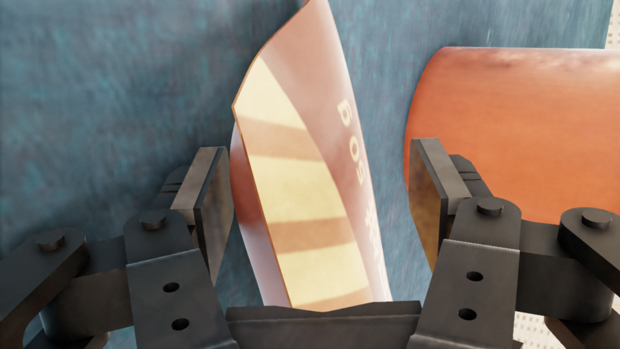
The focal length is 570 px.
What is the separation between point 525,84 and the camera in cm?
25.0

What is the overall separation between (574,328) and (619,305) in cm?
147.0

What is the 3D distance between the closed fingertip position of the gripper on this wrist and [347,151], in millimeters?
13

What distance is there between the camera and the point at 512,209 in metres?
0.111

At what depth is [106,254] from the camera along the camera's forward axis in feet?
0.370

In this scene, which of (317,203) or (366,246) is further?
(366,246)

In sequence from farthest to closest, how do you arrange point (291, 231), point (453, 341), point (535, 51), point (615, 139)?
point (535, 51) → point (615, 139) → point (291, 231) → point (453, 341)

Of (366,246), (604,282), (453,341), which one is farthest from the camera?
(366,246)

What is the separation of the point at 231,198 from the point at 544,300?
85 millimetres

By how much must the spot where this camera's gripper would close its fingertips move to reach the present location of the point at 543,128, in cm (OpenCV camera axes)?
(9.6, -2.1, 8.5)

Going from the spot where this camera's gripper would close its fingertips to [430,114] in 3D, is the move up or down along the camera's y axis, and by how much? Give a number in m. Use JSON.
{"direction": "up", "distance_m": 0.030}

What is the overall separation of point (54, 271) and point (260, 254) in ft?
0.168

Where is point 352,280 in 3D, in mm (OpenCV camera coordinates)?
(12, 30, 158)

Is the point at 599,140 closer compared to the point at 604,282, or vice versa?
the point at 604,282

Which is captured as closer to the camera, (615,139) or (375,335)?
(375,335)

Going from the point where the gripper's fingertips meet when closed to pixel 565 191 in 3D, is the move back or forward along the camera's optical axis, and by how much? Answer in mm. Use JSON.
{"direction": "forward", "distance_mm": 81}

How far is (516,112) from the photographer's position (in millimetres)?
247

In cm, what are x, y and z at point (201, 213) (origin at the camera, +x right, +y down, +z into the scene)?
(-2.3, 0.8, 12.0)

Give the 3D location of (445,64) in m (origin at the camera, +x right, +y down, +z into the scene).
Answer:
(0.067, -0.054, 0.280)

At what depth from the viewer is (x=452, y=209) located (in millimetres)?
120

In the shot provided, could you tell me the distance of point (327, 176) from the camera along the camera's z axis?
0.478 ft

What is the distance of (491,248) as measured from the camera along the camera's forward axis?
9.1 centimetres

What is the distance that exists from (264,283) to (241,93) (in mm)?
59

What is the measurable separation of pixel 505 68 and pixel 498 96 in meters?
0.017

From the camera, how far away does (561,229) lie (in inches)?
4.20

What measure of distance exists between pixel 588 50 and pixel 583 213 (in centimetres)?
18.1

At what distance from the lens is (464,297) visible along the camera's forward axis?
8.0 centimetres
